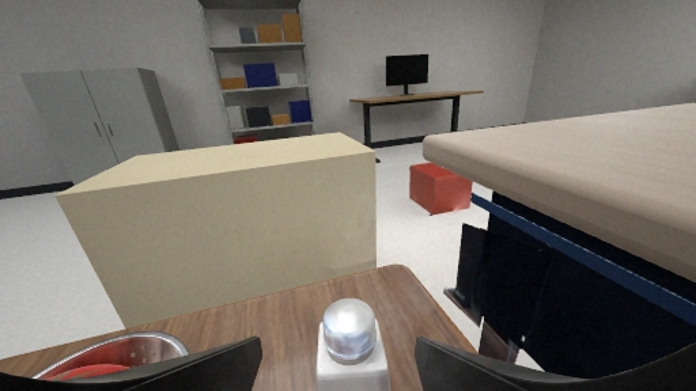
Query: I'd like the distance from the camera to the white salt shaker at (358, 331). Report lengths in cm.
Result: 10.8 cm from the camera.
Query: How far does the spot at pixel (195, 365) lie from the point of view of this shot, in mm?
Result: The camera is 67 mm from the spot at pixel (195, 365).
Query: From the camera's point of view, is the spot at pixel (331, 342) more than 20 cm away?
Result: no
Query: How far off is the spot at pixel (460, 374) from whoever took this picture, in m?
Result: The depth is 0.071 m.
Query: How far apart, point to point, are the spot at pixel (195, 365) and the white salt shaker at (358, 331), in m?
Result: ~0.061 m
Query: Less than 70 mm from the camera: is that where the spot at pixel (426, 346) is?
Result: no
